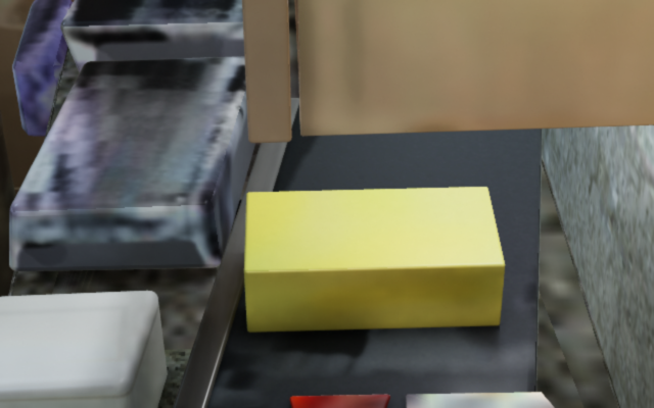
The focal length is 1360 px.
(1) How much farther away does pixel [652, 164] sit than the yellow box at [292, 276]? Reply in plain English.
Solution: The offset in depth of pixel [652, 164] relative to the yellow box at [292, 276] is 0.234 metres.
(2) How much farther away does pixel [344, 252] sit than pixel [472, 110]? Reply in plain English.
Solution: The offset in depth of pixel [344, 252] relative to pixel [472, 110] is 0.337 metres.
(3) How much farther away does pixel [594, 132] sit than pixel [332, 337]? Reply in plain English.
Solution: The offset in depth of pixel [594, 132] relative to pixel [332, 337] is 0.418 metres.
(4) Relative to the camera, is pixel [304, 406] nearer than pixel [646, 392]?
Solution: yes
